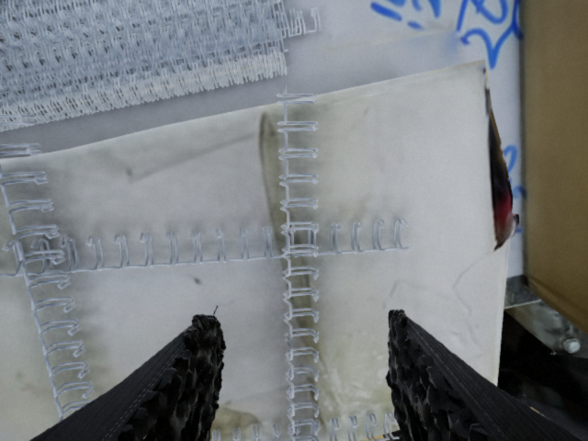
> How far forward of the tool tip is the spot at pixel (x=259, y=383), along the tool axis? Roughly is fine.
4 centimetres.
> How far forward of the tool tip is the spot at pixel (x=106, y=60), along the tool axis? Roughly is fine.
14 centimetres.
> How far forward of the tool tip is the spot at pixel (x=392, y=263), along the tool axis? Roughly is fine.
5 centimetres.
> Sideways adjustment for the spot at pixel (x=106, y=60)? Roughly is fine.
It comes to 10 centimetres to the left.
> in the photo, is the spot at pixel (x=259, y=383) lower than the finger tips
Yes.
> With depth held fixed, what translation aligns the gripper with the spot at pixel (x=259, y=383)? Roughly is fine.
Move the gripper 2 centimetres to the left and 6 centimetres down.
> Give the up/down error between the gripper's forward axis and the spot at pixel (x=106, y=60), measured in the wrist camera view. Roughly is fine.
Jog 5 centimetres up.
